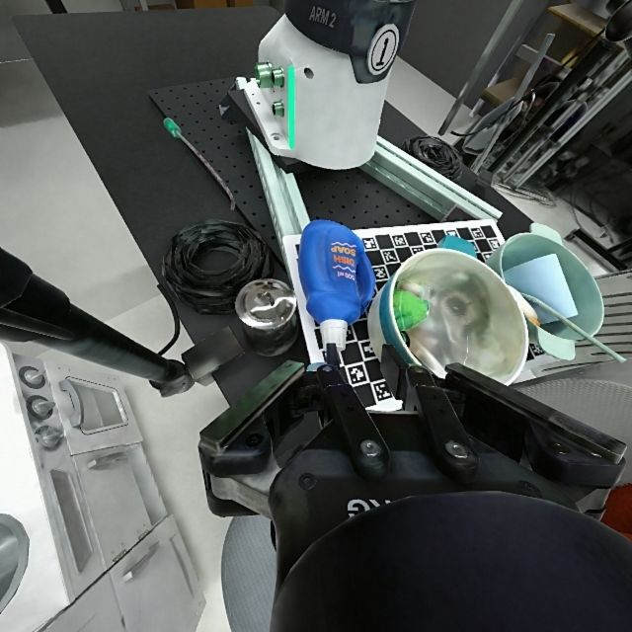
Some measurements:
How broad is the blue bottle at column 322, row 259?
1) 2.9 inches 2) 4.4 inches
1
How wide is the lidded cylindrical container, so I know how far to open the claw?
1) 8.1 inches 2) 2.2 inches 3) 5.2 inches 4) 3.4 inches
2
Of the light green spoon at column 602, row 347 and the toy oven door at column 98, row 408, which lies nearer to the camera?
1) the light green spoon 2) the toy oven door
1
